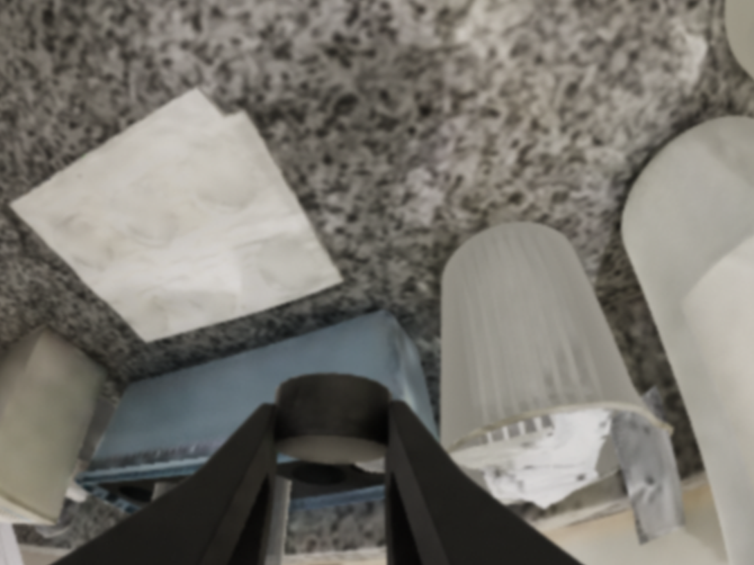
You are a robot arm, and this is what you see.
Operator: need width of the black vial cap @ (x=328, y=418)
Give it in inches.
Robot: 0.9 in.
Operator: I want to know how far the black vial cap @ (x=328, y=418) is from the white folded paper towel @ (x=202, y=189). Give it in inches.
Robot: 5.0 in.
Operator: Please report the distance between the lens and the white folded paper towel. Give it in inches.
Robot: 8.0 in.
